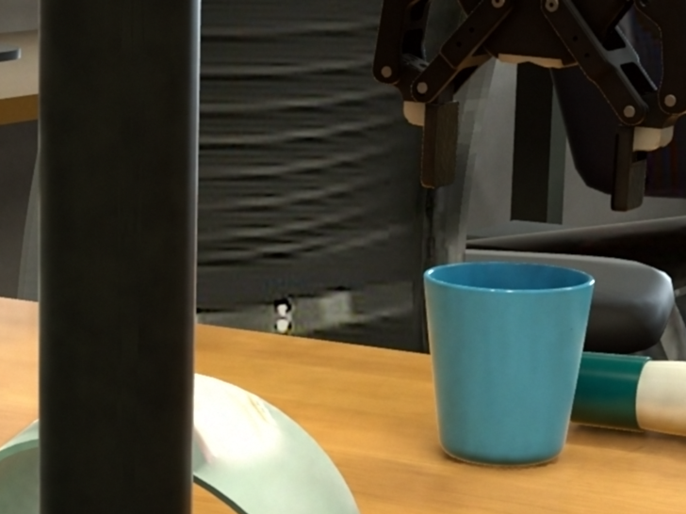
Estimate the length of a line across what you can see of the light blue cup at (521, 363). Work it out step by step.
True size ~ 6.6 cm
Endpoints: (431, 363), (579, 363)
Size in the image = 579 - 431 = 148 px
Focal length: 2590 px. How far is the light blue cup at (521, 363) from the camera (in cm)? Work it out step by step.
Depth = focal length * true size / size in the image = 2590 * 6.6 / 148 = 115.5 cm
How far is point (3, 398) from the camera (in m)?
1.303
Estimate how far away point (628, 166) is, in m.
1.126
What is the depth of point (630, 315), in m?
2.982
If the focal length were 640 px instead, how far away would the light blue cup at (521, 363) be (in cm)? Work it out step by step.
Depth = focal length * true size / size in the image = 640 * 6.6 / 148 = 28.5 cm
